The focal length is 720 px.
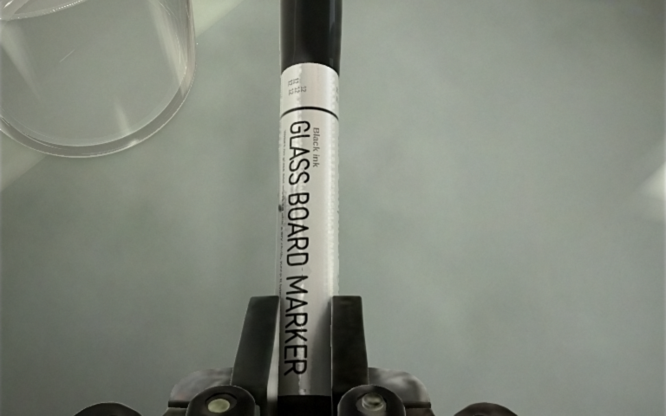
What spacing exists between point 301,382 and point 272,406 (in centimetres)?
1.2

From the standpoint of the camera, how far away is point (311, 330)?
6.49 inches

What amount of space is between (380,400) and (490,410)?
19mm

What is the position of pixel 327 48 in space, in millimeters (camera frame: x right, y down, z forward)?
(-2, -43, 193)

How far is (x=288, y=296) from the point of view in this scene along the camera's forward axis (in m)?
0.169

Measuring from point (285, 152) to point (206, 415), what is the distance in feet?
0.254

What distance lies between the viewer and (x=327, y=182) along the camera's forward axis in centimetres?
18.0

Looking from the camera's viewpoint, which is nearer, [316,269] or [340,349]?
[340,349]

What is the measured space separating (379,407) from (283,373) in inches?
1.59

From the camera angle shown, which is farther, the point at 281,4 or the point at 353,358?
the point at 281,4

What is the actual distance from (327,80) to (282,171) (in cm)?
2.8

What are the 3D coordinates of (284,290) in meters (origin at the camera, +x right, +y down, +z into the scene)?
(-0.011, 0.019, 0.170)

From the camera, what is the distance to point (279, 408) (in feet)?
0.529

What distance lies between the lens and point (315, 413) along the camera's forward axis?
0.159 m

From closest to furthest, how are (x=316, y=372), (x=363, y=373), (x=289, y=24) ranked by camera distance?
1. (x=363, y=373)
2. (x=316, y=372)
3. (x=289, y=24)

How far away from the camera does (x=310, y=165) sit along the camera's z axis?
0.589 feet

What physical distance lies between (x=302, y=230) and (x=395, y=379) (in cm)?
4.5

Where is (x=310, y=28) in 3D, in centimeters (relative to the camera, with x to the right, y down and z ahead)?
(-0.6, -4.8, 19.3)

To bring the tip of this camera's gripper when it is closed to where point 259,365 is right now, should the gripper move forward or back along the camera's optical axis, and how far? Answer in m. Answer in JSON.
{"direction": "back", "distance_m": 0.031}

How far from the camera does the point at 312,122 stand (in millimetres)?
184

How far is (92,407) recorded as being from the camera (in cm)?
12.8

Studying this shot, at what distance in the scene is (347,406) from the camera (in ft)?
0.420

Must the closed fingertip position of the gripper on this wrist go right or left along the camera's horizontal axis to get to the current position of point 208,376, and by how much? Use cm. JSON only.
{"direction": "left", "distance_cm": 1.8}

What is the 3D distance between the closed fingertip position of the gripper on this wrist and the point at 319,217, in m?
0.027

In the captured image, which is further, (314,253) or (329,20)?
(329,20)

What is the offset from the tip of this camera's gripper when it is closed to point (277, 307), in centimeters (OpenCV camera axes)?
(-0.6, -0.7, -1.0)

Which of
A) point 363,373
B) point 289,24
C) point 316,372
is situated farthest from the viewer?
point 289,24
